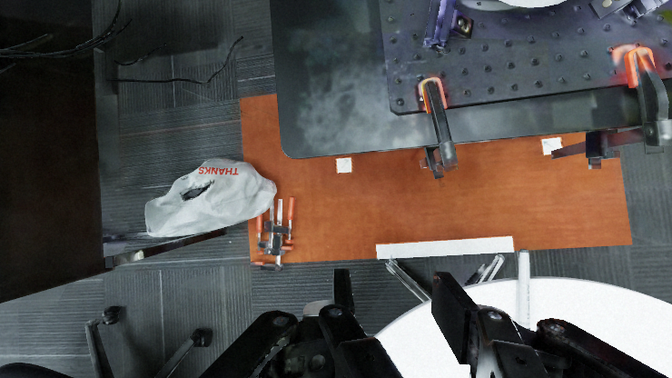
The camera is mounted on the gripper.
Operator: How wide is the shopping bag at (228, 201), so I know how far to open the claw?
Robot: 20.7 cm
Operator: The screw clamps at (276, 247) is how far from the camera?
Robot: 112.7 cm
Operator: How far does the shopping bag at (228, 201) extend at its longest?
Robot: 37.3 cm
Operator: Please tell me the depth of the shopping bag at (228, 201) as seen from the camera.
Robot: 102.4 cm
